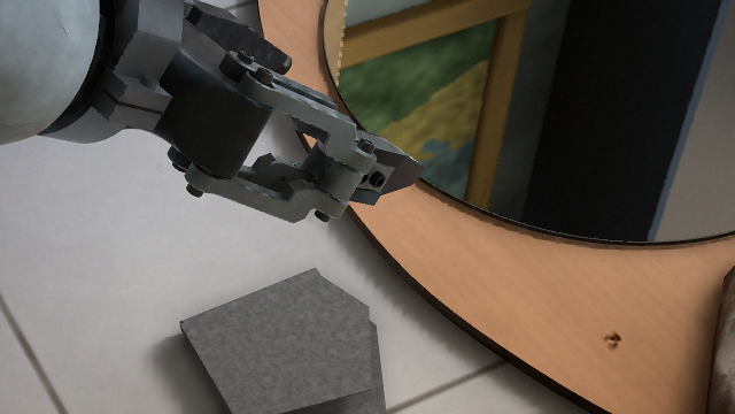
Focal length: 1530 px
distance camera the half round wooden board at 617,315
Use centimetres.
roughly 77.8 centimetres
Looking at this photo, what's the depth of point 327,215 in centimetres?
roughly 47.0 centimetres
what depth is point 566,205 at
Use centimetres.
roughly 82.6 centimetres
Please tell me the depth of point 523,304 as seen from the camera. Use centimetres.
roughly 77.8 centimetres
